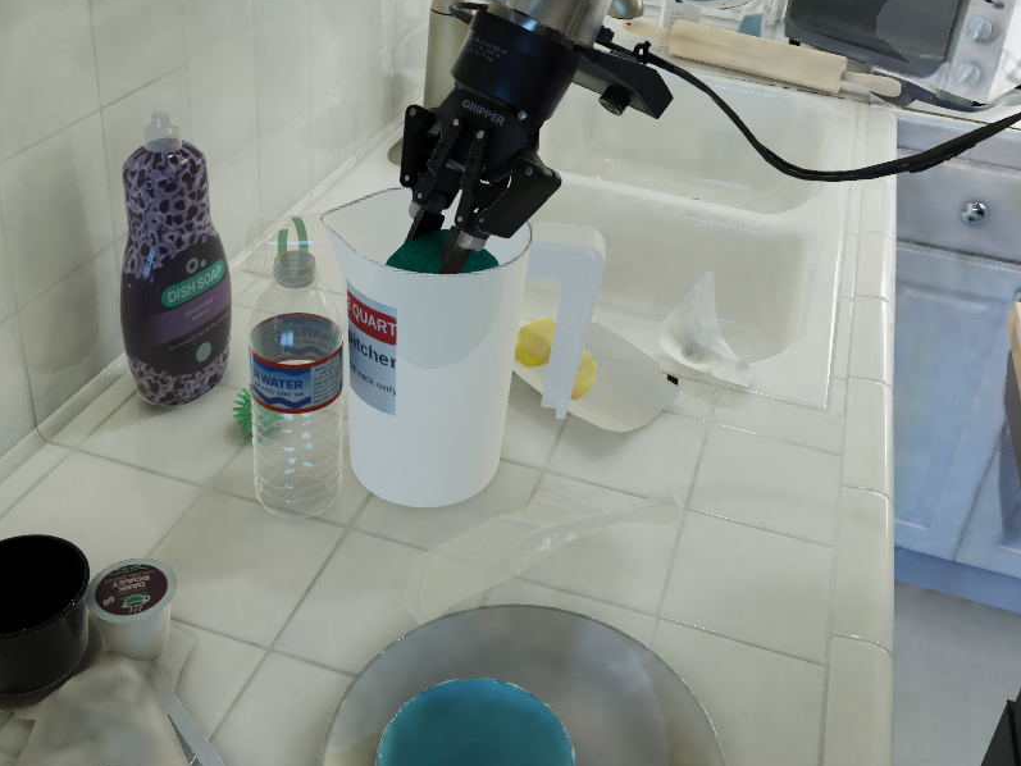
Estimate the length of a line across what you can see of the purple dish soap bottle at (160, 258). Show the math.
Actual span ≈ 8.4 cm
Opposite edges: (122, 258), (227, 258)
Span in the image = 227 − 122 = 105 px
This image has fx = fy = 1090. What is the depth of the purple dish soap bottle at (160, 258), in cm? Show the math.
Distance from the camera = focal length × actual span / span in the image = 1090 × 8.4 / 105 = 87.2 cm
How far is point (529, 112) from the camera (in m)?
0.710
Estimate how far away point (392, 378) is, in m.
0.738
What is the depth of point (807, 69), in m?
1.656
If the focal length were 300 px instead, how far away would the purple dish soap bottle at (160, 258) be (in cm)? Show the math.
Distance from the camera = focal length × actual span / span in the image = 300 × 8.4 / 105 = 24.0 cm
